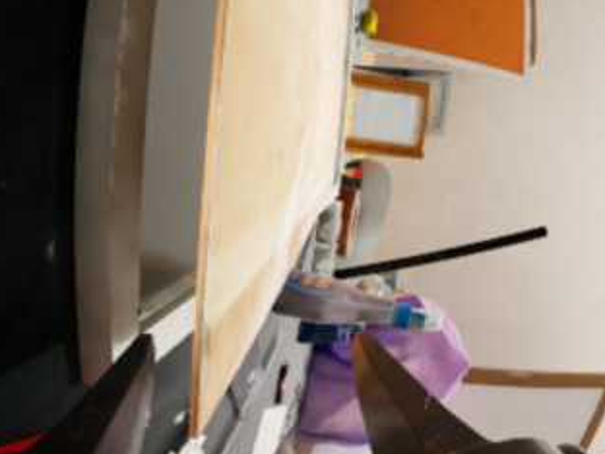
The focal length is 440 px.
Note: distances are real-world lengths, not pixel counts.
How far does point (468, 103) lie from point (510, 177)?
27.8 cm

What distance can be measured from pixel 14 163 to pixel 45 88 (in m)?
0.03

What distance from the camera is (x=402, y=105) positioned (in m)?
0.76

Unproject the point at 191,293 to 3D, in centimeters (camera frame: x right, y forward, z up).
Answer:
(-6.4, 24.7, -4.0)

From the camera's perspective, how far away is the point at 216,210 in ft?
0.38

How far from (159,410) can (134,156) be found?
192 millimetres

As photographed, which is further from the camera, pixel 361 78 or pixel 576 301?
pixel 576 301

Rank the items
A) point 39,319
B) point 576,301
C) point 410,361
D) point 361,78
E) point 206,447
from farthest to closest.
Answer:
point 576,301, point 410,361, point 361,78, point 206,447, point 39,319

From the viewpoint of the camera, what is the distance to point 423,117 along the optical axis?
2.524 feet

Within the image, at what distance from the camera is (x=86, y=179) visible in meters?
0.15

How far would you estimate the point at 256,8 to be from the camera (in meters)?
0.12

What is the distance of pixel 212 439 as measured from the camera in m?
0.39

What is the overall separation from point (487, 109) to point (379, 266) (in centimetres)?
81.8

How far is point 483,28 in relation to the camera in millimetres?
962

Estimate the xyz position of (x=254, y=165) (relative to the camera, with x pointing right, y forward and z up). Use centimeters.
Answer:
(-1.7, 15.3, 2.2)

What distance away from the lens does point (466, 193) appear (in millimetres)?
1353

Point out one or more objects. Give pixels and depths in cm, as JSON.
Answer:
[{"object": "purplish bottle", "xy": [309, 288], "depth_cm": 47.4}]

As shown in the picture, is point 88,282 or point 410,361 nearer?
point 88,282
